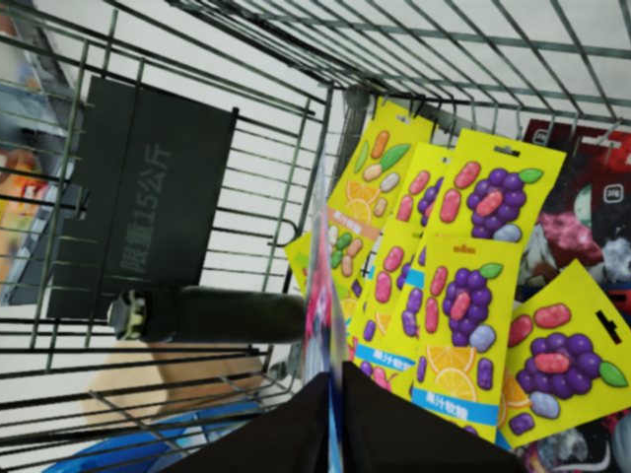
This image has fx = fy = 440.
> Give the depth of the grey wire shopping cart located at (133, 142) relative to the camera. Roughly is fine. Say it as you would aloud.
forty-nine centimetres
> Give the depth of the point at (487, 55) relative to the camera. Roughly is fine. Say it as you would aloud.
ninety centimetres
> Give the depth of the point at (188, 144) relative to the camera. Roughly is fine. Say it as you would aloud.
fifty-one centimetres
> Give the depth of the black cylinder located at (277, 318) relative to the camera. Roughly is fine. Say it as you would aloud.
fifty-six centimetres
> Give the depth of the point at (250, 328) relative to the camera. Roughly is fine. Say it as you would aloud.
fifty-four centimetres
